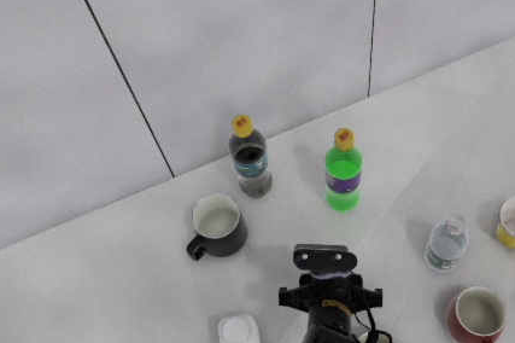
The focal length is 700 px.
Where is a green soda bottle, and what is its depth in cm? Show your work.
Position in the image: (349, 163)
Endpoints: (324, 178), (360, 178)
Span in the image = 360 - 324 = 36 px
True span ~ 5.9 cm
Depth = focal length * true span / span in the image = 700 * 5.9 / 36 = 114.7 cm
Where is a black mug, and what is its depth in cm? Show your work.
Position in the image: (226, 238)
Endpoints: (217, 193), (217, 257)
Span in the image = 257 - 193 = 64 px
True span ~ 11.2 cm
Depth = focal length * true span / span in the image = 700 * 11.2 / 64 = 122.5 cm
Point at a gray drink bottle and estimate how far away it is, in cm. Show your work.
Position in the image: (255, 168)
Endpoints: (234, 169), (268, 158)
Span in the image = sqrt((268 - 234)**2 + (169 - 158)**2) = 36 px
True span ~ 6.0 cm
Depth = focal length * true span / span in the image = 700 * 6.0 / 36 = 116.7 cm
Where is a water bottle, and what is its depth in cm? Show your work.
Position in the image: (455, 234)
Endpoints: (430, 233), (465, 251)
Span in the image = sqrt((465 - 430)**2 + (251 - 233)**2) = 39 px
True span ~ 6.1 cm
Depth = focal length * true span / span in the image = 700 * 6.1 / 39 = 109.5 cm
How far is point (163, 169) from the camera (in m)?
1.27
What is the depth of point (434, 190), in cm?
127.5
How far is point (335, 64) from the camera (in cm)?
122.3
